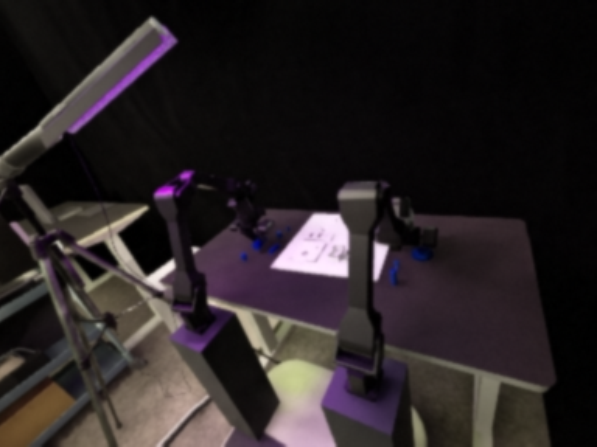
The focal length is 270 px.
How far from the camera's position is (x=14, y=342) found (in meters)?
1.488

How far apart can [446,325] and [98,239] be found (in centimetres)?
195.8

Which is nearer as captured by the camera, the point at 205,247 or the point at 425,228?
the point at 425,228

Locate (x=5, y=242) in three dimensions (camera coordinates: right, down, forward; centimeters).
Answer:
(-129.4, 9.0, 130.7)

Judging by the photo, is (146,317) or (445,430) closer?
(445,430)

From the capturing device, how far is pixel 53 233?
0.822 m

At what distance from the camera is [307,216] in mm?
1266

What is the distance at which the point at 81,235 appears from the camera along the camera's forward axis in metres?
1.758

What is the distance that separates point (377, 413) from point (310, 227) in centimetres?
74.4

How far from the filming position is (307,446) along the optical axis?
0.913 meters

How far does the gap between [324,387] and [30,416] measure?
4.817ft

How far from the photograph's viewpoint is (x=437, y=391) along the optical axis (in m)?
1.203

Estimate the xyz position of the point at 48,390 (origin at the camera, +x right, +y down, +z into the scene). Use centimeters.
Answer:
(-124.6, 84.7, 146.4)

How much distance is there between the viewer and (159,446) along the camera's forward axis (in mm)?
1334

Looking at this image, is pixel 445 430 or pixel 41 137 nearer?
pixel 41 137

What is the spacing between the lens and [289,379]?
1133 mm

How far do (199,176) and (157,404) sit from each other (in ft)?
4.691
